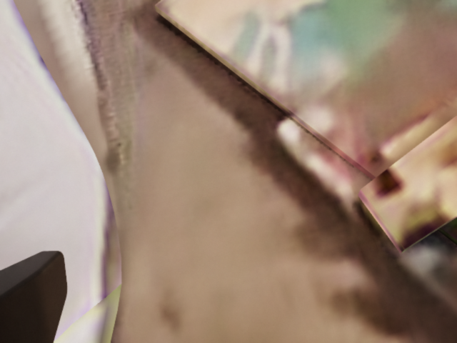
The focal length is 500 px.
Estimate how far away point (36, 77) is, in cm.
29.1
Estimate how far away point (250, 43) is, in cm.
44.9
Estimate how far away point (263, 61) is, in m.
0.440
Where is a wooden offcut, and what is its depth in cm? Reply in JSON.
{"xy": [420, 195], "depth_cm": 36.2}
